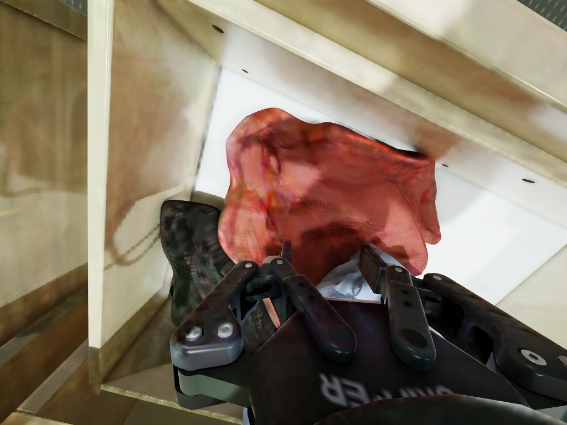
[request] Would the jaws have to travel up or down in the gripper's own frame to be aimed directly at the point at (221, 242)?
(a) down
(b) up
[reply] a
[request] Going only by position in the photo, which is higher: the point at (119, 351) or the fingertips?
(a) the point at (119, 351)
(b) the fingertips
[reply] b
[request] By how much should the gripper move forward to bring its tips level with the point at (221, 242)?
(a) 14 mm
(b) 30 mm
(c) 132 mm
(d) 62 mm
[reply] d
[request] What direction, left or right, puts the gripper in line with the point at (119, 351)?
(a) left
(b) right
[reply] a
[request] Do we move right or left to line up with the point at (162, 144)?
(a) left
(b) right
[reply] a
